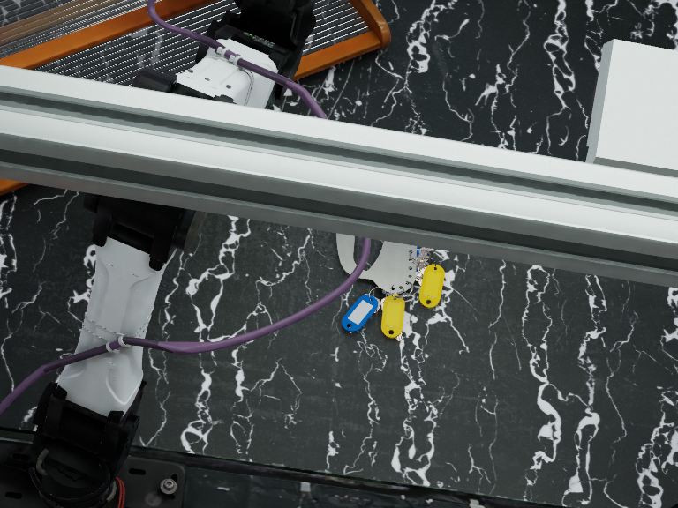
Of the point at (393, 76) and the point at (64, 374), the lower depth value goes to the point at (64, 374).
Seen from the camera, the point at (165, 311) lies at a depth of 2.06 m.
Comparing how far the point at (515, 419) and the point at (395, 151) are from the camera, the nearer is the point at (395, 151).
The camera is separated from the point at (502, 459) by 2.03 m.
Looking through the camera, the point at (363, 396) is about 2.04 m away.
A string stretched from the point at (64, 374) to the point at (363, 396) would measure 0.36 m.
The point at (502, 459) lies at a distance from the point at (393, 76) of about 0.47 m.
